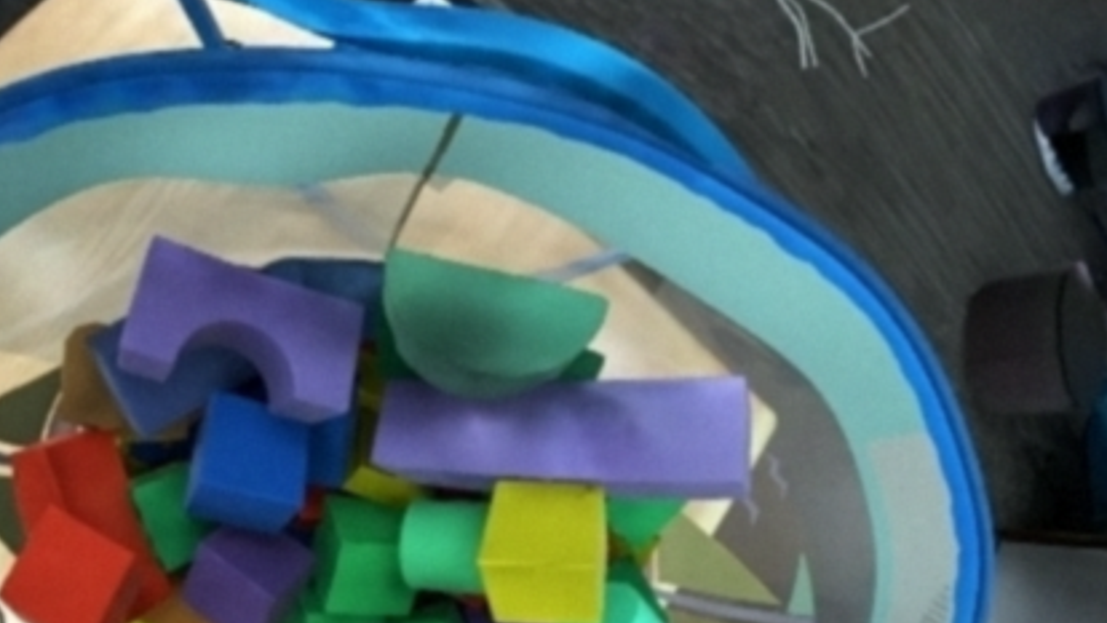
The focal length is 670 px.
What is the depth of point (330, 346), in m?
0.200
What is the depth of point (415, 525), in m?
0.218
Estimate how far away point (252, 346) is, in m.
0.204
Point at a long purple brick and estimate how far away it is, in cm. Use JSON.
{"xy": [675, 447], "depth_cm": 19.5}
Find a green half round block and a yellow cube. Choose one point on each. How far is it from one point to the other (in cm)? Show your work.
Green half round block: pixel (496, 322), depth ≈ 21.0 cm
Yellow cube: pixel (530, 557), depth ≈ 18.1 cm
Gap across the image ≈ 6.8 cm
Depth gap = 21.0 - 18.1 = 2.9 cm
Distance = sqrt(gap across the image^2 + depth gap^2) = sqrt(6.8^2 + 2.9^2) = 7.4 cm
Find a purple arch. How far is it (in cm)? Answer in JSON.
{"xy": [180, 306], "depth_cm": 17.6}
